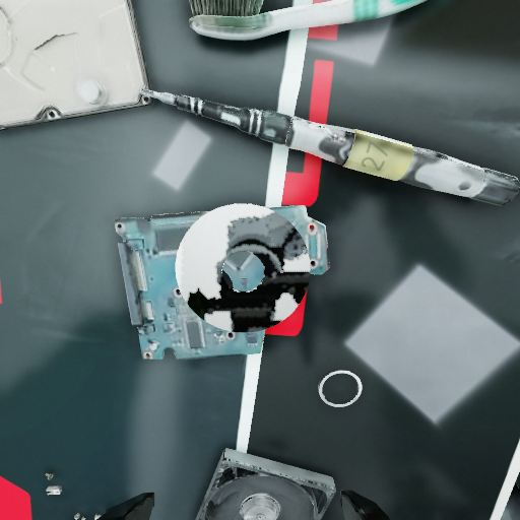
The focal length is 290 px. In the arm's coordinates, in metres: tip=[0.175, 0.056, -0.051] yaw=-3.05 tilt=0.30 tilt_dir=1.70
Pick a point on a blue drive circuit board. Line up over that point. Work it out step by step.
Blue drive circuit board: pixel (153, 306)
Where the gripper would land: (248, 410)
Error right in the image: about -0.047 m
Error up in the image: about 0.065 m
Image right, in the arm's axes = (cos(yaw), sin(yaw)) = (cos(-3.05), sin(-3.05)) = (-0.996, -0.091)
Image up, in the arm's axes = (-sin(yaw), cos(yaw)) = (0.091, -0.996)
Move = error right * image right + error up * image up = -0.047 * (-0.996, -0.091) + 0.065 * (0.091, -0.996) = (0.053, -0.060) m
Goal = tip + move = (0.175, 0.056) + (0.053, -0.060) = (0.228, -0.004) m
Distance to move = sqrt(0.053^2 + (-0.060)^2) = 0.080 m
Lined up already (within 0.02 m)? 0.080 >= 0.02, so no
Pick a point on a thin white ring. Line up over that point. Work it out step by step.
Thin white ring: pixel (355, 396)
Where the gripper would land: (248, 410)
Error right in the image: about 0.059 m
Error up in the image: about 0.011 m
Image right, in the arm's axes = (cos(yaw), sin(yaw)) = (cos(-3.05), sin(-3.05)) = (-0.996, -0.091)
Image up, in the arm's axes = (-sin(yaw), cos(yaw)) = (0.091, -0.996)
Move = error right * image right + error up * image up = 0.059 * (-0.996, -0.091) + 0.011 * (0.091, -0.996) = (-0.058, -0.016) m
Goal = tip + move = (0.175, 0.056) + (-0.058, -0.016) = (0.117, 0.040) m
Distance to move = sqrt((-0.058)^2 + (-0.016)^2) = 0.060 m
Lined up already (within 0.02 m)? 0.060 >= 0.02, so no
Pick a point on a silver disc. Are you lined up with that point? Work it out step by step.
Silver disc: pixel (215, 229)
Where the gripper would land: (248, 410)
Error right in the image: about -0.015 m
Error up in the image: about 0.104 m
Image right, in the arm's axes = (cos(yaw), sin(yaw)) = (cos(-3.05), sin(-3.05)) = (-0.996, -0.091)
Image up, in the arm's axes = (-sin(yaw), cos(yaw)) = (0.091, -0.996)
Move = error right * image right + error up * image up = -0.015 * (-0.996, -0.091) + 0.104 * (0.091, -0.996) = (0.024, -0.102) m
Goal = tip + move = (0.175, 0.056) + (0.024, -0.102) = (0.199, -0.046) m
Distance to move = sqrt(0.024^2 + (-0.102)^2) = 0.105 m
Lined up (within 0.02 m)? 0.105 >= 0.02, so no
